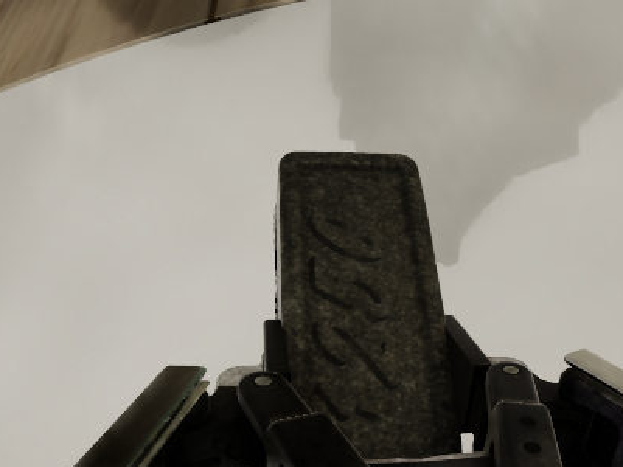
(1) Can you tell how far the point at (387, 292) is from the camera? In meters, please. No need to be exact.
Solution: 0.17
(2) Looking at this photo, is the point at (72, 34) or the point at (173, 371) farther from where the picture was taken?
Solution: point at (72, 34)
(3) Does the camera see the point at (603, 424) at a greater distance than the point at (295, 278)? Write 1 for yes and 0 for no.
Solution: 0
